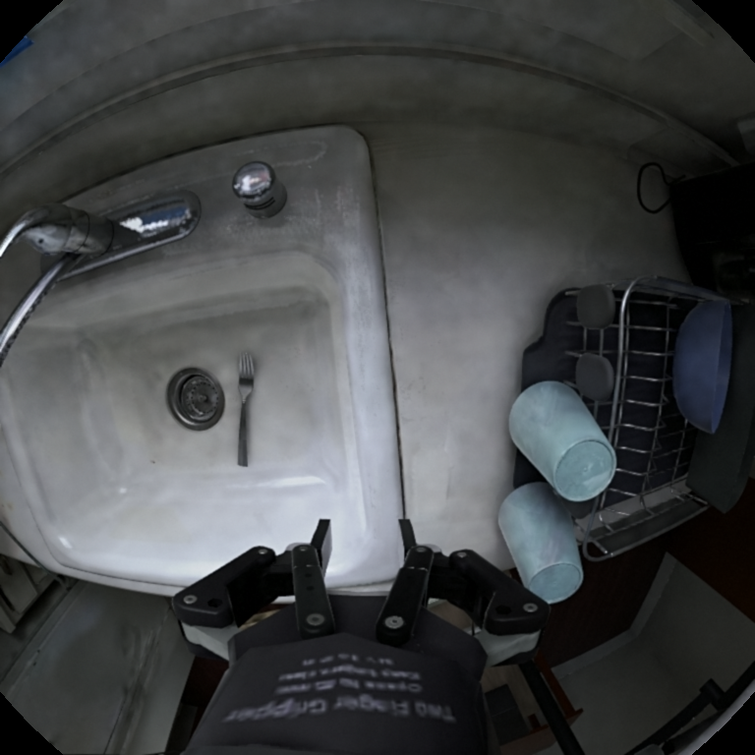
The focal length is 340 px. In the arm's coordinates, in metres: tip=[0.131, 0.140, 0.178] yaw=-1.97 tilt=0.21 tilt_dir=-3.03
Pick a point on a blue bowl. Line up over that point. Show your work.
Blue bowl: pixel (705, 366)
Spot straight below the gripper: (354, 434)
Error right in the picture ≈ 0.363 m
Error up in the picture ≈ 0.094 m
Picture right, in the arm's axes = (cos(yaw), sin(yaw)) = (cos(-1.97), sin(-1.97)) = (-0.389, -0.921)
Picture up, in the arm's axes = (-sin(yaw), cos(yaw)) = (0.921, -0.389)
Move = error right · picture right + error up · picture up = 0.363 · (-0.389, -0.921) + 0.094 · (0.921, -0.389) = (-0.055, -0.371) m
New position = tip + move = (0.131, 0.140) + (-0.055, -0.371) = (0.076, -0.231) m
Distance to move = √((-0.055)² + (-0.371)²) = 0.375 m
Lined up to begin with (within 0.02 m)? 0.375 ≥ 0.02, so no
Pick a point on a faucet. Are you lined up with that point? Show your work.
Faucet: pixel (110, 243)
Spot straight below the gripper: (354, 434)
Error right in the picture ≈ -0.271 m
Error up in the picture ≈ 0.225 m
Picture right, in the arm's axes = (cos(yaw), sin(yaw)) = (cos(-1.97), sin(-1.97)) = (-0.389, -0.921)
Picture up, in the arm's axes = (-sin(yaw), cos(yaw)) = (0.921, -0.389)
Move = error right · picture right + error up · picture up = -0.271 · (-0.389, -0.921) + 0.225 · (0.921, -0.389) = (0.313, 0.162) m
New position = tip + move = (0.131, 0.140) + (0.313, 0.162) = (0.444, 0.302) m
Distance to move = √(0.313² + 0.162²) = 0.352 m
Lined up (within 0.02 m)? 0.352 ≥ 0.02, so no
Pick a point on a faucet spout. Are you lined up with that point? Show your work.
Faucet spout: pixel (56, 274)
Spot straight below the gripper: (354, 434)
Error right in the picture ≈ -0.306 m
Error up in the picture ≈ 0.190 m
Picture right, in the arm's axes = (cos(yaw), sin(yaw)) = (cos(-1.97), sin(-1.97)) = (-0.389, -0.921)
Picture up, in the arm's axes = (-sin(yaw), cos(yaw)) = (0.921, -0.389)
Move = error right · picture right + error up · picture up = -0.306 · (-0.389, -0.921) + 0.190 · (0.921, -0.389) = (0.294, 0.208) m
New position = tip + move = (0.131, 0.140) + (0.294, 0.208) = (0.425, 0.348) m
Distance to move = √(0.294² + 0.208²) = 0.360 m
Lined up (within 0.02 m)? 0.360 ≥ 0.02, so no
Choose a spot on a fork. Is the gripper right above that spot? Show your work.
Fork: pixel (247, 390)
Spot straight below the gripper: (354, 434)
Error right in the picture ≈ -0.169 m
Error up in the picture ≈ 0.014 m
Picture right, in the arm's axes = (cos(yaw), sin(yaw)) = (cos(-1.97), sin(-1.97)) = (-0.389, -0.921)
Picture up, in the arm's axes = (-sin(yaw), cos(yaw)) = (0.921, -0.389)
Move = error right · picture right + error up · picture up = -0.169 · (-0.389, -0.921) + 0.014 · (0.921, -0.389) = (0.079, 0.150) m
New position = tip + move = (0.131, 0.140) + (0.079, 0.150) = (0.210, 0.290) m
Distance to move = √(0.079² + 0.150²) = 0.170 m
Lined up (within 0.02 m)? 0.170 ≥ 0.02, so no
